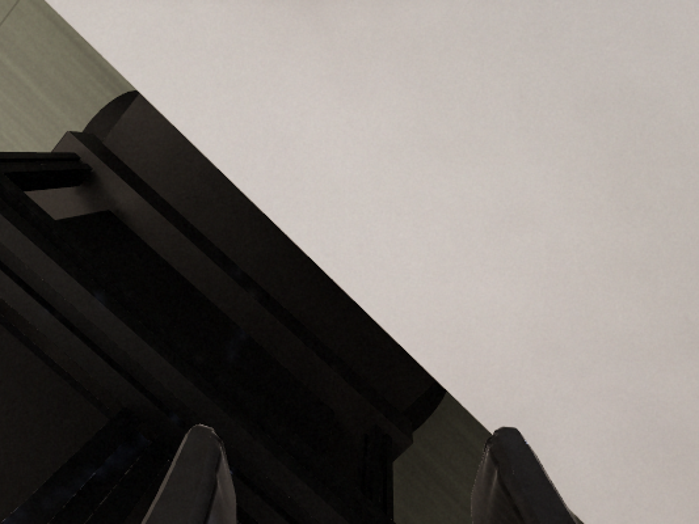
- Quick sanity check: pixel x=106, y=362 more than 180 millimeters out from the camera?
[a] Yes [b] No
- a
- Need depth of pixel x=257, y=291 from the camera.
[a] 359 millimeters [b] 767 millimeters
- b
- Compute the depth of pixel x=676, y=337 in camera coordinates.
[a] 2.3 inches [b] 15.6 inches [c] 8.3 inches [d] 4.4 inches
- c
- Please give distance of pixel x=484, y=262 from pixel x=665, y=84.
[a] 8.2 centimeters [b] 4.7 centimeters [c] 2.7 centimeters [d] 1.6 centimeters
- a
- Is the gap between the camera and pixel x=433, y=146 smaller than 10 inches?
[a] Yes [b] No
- a
